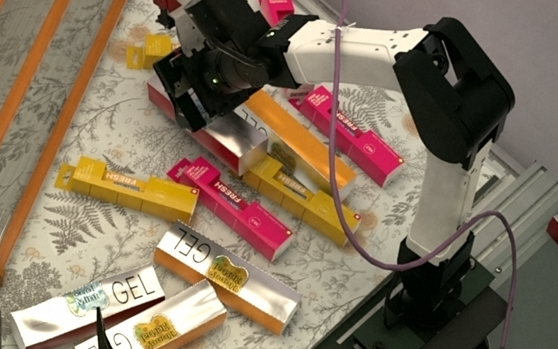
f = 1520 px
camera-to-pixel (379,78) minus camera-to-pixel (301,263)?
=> roughly -30 cm
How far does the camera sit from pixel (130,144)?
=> roughly 197 cm
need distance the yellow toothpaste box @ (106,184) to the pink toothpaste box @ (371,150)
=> roughly 35 cm
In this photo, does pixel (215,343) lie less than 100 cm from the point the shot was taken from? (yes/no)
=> no
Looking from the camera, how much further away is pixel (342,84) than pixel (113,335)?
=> roughly 30 cm
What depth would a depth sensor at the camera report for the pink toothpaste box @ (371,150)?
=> roughly 199 cm
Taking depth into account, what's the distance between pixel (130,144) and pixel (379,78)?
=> roughly 46 cm
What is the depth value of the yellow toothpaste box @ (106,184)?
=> roughly 189 cm
